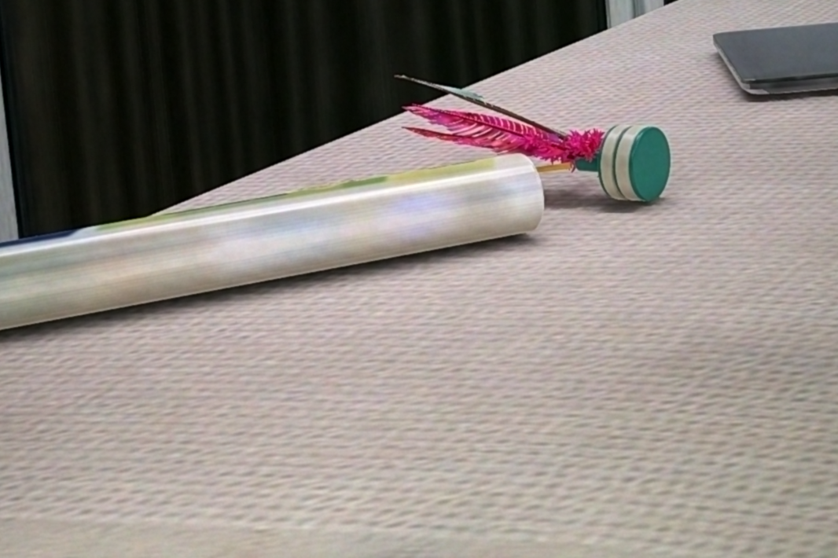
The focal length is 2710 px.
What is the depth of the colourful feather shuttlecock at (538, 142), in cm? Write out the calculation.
Real span ≈ 12.7 cm
Edges: (429, 121), (669, 169)
Span in pixels = sqrt((669 - 429)^2 + (169 - 121)^2) = 245 px
Distance = focal length * real span / span in pixels = 2710 * 12.7 / 245 = 140.5 cm
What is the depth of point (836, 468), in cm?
89.7
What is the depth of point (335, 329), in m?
1.15
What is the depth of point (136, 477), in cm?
96.4
